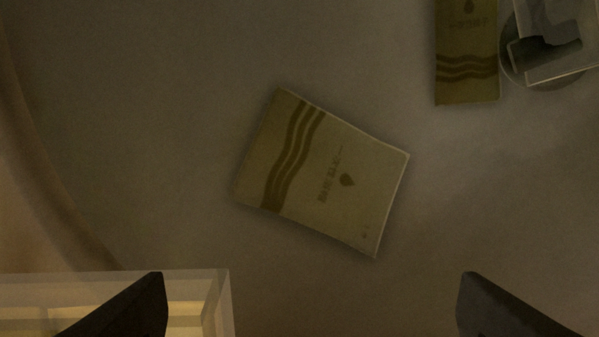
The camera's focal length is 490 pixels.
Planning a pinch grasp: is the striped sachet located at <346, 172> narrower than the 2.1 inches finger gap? No.
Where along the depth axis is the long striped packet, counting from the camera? Looks like 12.7 inches.
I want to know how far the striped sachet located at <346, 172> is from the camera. The striped sachet located at <346, 172> sits about 11.8 inches away.
